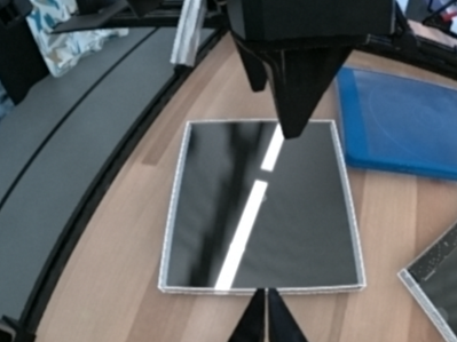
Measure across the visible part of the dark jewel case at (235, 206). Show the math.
Real span ~ 12.4 cm
Endpoints: (170, 206), (352, 206)
Span in pixels = 352 - 170 = 182 px
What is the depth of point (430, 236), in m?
0.196
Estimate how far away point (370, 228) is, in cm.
20.0
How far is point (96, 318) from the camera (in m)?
0.163
